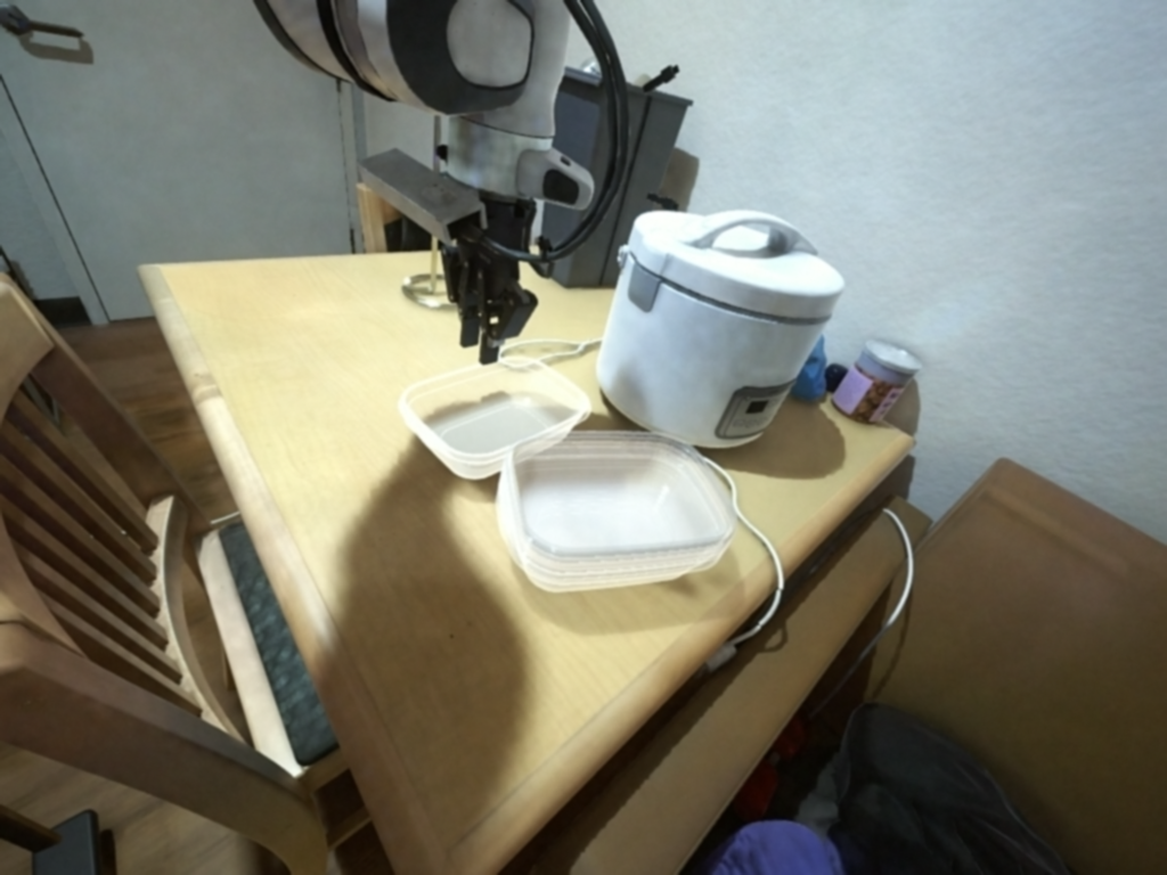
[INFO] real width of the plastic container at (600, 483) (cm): 21
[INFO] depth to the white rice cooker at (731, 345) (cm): 51
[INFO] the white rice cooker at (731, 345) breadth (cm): 25
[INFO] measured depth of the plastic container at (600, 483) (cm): 49
